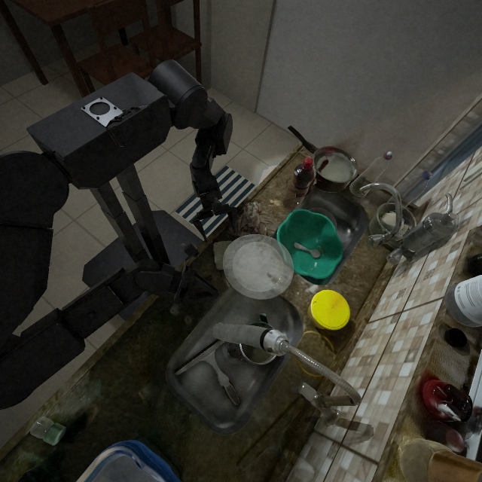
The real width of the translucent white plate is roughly 23.0 cm.
